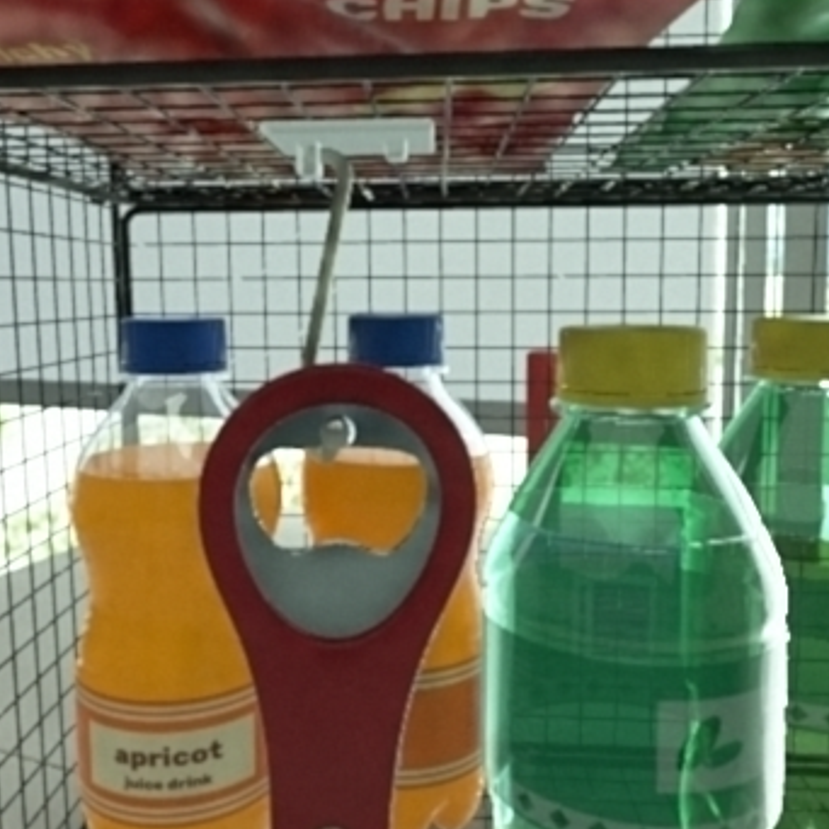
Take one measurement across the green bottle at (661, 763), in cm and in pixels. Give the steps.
Actual size: about 6.0 cm
Opposite edges: (482, 763), (782, 763)
Size in the image = 782 - 482 = 300 px
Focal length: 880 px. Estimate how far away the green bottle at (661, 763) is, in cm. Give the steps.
Distance from the camera = focal length * actual size / size in the image = 880 * 6.0 / 300 = 17.6 cm
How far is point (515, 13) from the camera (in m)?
0.12
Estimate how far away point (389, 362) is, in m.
0.27
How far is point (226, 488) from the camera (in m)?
0.14
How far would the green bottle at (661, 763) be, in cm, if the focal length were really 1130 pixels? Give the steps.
Distance from the camera = focal length * actual size / size in the image = 1130 * 6.0 / 300 = 22.6 cm
